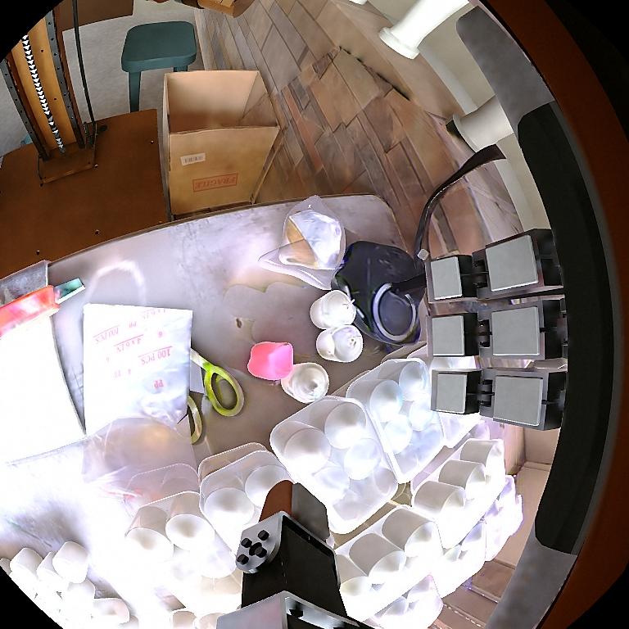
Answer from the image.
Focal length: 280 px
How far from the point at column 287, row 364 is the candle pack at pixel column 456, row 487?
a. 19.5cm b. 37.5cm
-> a
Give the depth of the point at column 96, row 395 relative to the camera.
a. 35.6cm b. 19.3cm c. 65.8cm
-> b
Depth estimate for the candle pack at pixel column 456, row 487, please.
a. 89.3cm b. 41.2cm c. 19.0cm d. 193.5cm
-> c
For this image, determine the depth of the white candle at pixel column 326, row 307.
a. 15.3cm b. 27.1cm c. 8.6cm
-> b
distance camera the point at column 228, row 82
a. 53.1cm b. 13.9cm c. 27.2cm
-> a
